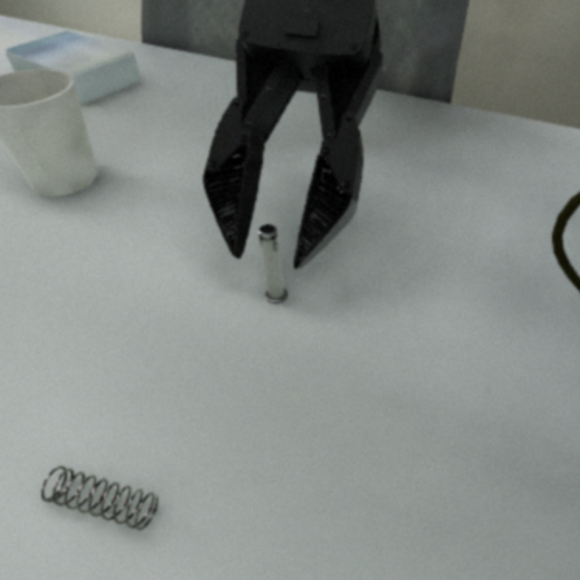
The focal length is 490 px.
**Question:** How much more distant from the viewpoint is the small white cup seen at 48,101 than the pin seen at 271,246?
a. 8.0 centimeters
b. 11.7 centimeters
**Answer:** a. 8.0 centimeters

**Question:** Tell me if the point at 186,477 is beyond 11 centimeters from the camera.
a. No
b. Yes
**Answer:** b. Yes

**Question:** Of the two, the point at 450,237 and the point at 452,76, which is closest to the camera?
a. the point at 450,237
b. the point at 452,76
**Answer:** a. the point at 450,237

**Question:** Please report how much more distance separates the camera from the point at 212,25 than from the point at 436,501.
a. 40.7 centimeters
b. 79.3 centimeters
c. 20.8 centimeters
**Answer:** a. 40.7 centimeters

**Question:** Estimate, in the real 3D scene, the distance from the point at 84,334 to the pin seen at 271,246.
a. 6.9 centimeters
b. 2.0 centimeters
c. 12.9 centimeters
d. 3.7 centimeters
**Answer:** c. 12.9 centimeters

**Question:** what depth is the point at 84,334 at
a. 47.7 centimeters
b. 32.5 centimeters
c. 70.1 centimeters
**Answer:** b. 32.5 centimeters

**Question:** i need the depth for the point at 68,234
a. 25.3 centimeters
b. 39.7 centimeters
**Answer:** b. 39.7 centimeters

